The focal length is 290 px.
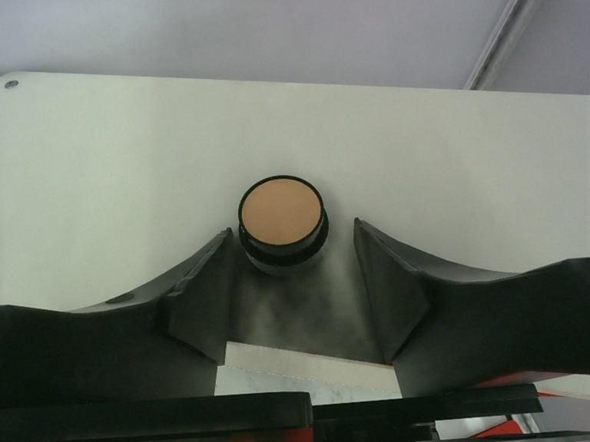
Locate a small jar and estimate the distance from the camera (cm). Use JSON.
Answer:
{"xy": [283, 242], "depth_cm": 12.5}

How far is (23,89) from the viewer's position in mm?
244

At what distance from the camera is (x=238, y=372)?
436 millimetres

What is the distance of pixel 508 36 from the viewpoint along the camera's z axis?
11.80 inches

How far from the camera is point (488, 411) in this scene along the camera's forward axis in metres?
0.068

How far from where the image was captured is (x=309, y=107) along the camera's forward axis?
21.3 cm

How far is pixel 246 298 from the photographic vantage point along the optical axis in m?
0.142

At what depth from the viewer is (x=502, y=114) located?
19.9cm

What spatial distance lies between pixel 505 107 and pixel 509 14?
178 millimetres

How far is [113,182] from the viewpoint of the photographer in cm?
18.5

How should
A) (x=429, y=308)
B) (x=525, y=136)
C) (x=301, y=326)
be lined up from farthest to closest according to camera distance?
(x=525, y=136)
(x=301, y=326)
(x=429, y=308)

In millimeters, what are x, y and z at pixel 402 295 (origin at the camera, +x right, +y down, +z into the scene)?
(34, 24, 90)

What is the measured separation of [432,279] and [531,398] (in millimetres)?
36

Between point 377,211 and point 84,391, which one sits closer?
point 84,391

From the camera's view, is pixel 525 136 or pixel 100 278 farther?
pixel 525 136

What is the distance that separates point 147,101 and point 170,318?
0.211 metres

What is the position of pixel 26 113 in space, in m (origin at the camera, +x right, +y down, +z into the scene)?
(-0.214, -0.086, 0.227)

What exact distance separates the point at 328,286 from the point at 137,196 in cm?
13.0
